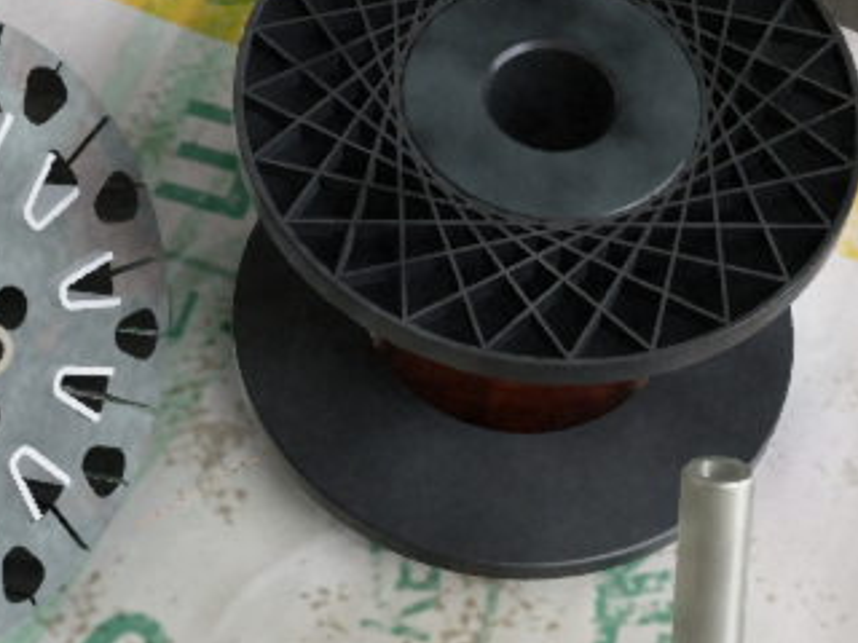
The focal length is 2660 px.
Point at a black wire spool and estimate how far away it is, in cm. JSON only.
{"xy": [526, 379], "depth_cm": 47.9}
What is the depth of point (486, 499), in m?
0.546
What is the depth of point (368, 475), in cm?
54.8
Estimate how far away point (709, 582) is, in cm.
44.1
